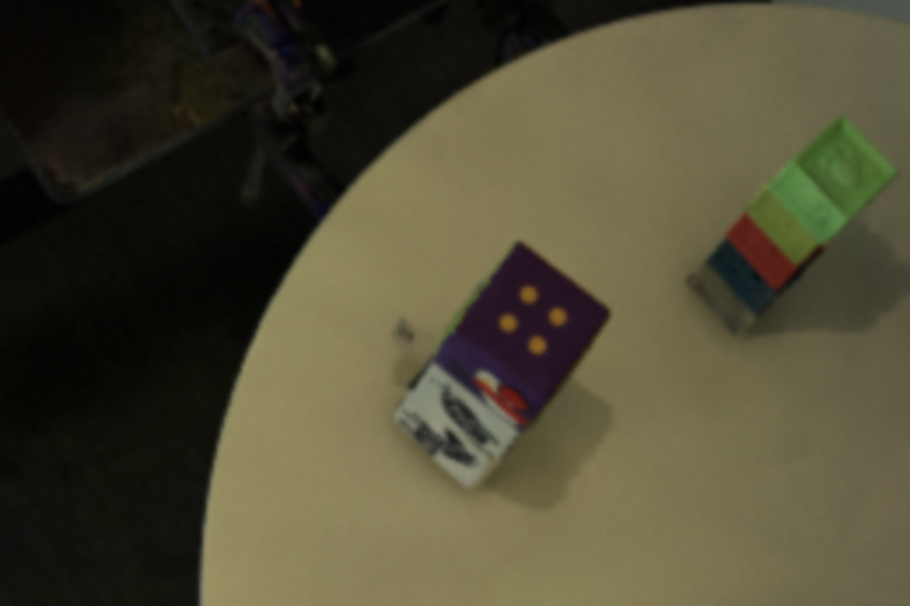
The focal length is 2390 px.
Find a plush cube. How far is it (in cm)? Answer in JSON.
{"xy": [460, 467], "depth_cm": 167.8}
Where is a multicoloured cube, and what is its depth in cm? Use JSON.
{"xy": [519, 376], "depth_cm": 149.6}
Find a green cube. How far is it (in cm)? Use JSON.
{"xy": [838, 187], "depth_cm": 157.1}
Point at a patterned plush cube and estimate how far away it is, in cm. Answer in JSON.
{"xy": [432, 394], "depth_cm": 160.9}
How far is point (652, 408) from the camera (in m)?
1.763
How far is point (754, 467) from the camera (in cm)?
176.5
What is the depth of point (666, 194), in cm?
183.0
